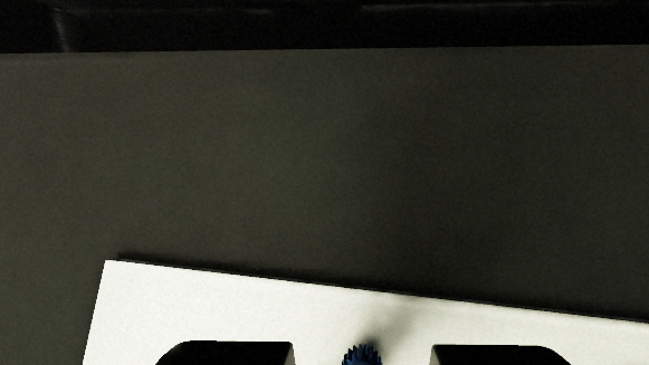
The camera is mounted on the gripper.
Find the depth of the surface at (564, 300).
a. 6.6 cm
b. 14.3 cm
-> b
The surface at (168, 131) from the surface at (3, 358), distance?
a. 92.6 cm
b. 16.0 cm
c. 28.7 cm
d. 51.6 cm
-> b
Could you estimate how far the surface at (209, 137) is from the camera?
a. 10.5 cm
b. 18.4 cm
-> b
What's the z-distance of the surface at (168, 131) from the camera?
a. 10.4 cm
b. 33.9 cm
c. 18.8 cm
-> c
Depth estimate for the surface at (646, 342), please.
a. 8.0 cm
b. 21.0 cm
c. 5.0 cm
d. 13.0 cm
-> d
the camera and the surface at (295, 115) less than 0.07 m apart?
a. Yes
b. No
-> b
